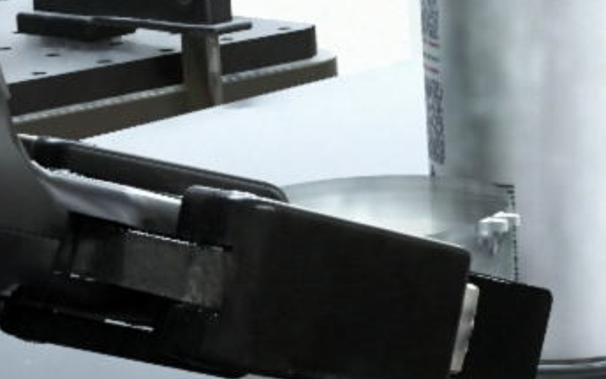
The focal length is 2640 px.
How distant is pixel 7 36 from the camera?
3.441 ft

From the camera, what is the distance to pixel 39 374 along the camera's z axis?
0.629 metres

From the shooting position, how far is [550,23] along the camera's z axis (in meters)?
0.578

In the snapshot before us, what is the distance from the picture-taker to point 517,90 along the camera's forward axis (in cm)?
58.3

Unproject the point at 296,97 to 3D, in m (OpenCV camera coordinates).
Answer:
(-0.002, -0.034, 0.970)

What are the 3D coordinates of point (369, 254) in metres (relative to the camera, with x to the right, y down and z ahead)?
(0.011, 0.011, 0.430)

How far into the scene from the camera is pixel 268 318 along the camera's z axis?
0.415 metres

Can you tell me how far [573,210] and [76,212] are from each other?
18.4cm

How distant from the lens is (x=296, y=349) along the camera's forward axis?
1.379 feet

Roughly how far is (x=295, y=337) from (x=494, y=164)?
0.177 metres

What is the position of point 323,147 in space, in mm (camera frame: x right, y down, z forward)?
(7, -14, 877)

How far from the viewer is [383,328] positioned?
435 millimetres

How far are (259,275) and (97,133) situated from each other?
548mm

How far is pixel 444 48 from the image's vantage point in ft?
1.946

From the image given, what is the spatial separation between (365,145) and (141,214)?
446 mm

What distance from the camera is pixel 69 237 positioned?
0.431 metres
